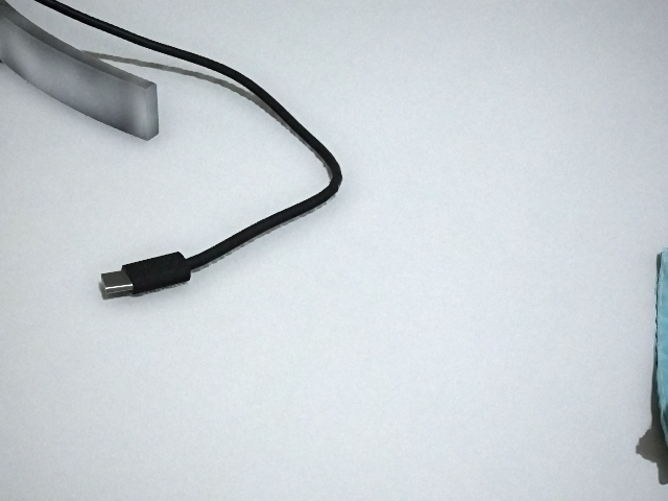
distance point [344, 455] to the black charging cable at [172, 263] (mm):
85
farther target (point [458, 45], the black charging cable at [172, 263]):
point [458, 45]
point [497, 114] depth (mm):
464
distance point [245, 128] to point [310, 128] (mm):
23
